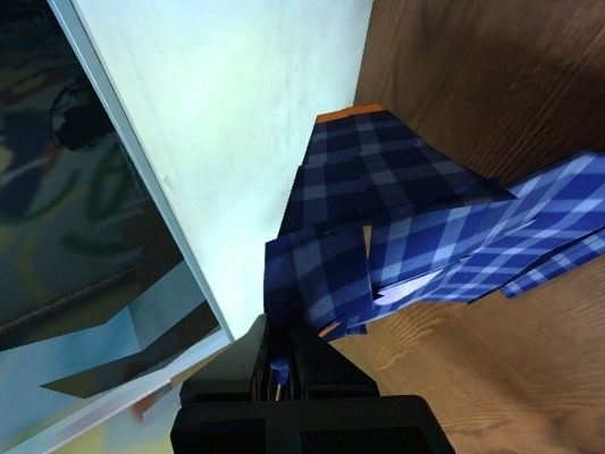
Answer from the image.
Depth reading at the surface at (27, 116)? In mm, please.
297 millimeters
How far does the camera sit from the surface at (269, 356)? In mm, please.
143 millimeters
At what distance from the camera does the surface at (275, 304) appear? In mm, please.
149 millimeters
